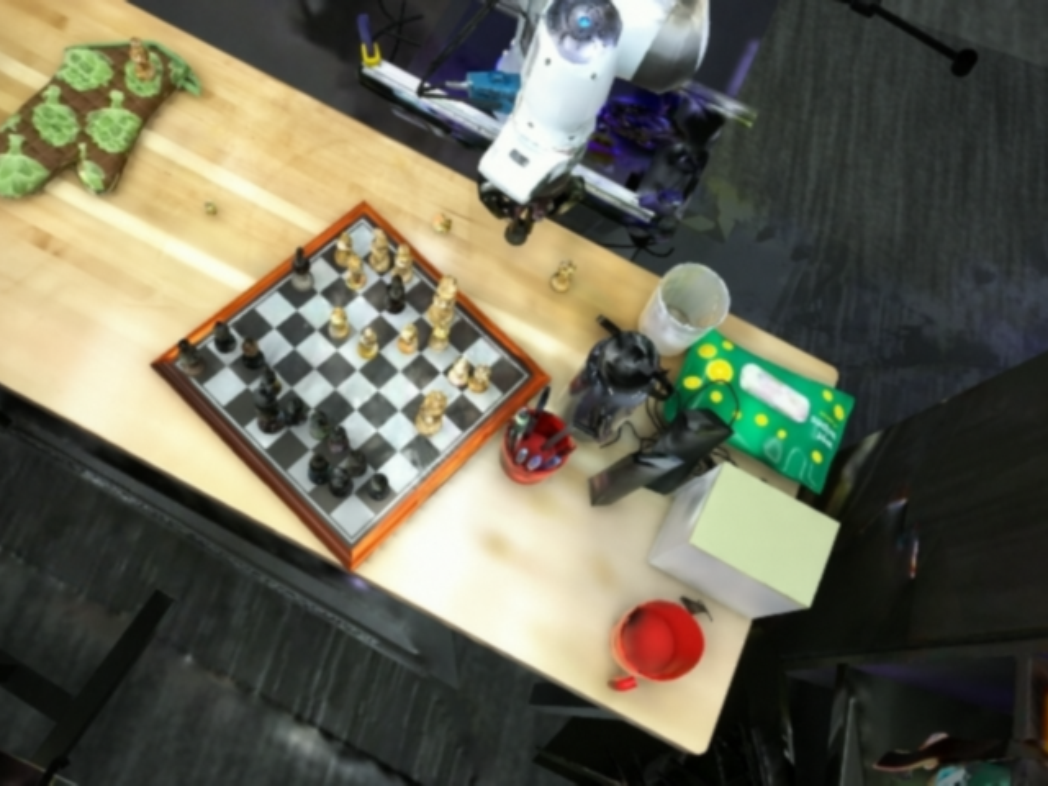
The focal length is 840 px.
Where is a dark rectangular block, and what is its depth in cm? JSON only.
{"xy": [619, 474], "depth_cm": 102.3}
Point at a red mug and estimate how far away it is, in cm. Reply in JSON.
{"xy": [642, 644], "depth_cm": 107.4}
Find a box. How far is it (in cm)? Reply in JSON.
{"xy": [729, 557], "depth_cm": 97.7}
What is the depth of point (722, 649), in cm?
109.6
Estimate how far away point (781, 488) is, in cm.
118.5
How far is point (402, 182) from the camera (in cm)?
125.8
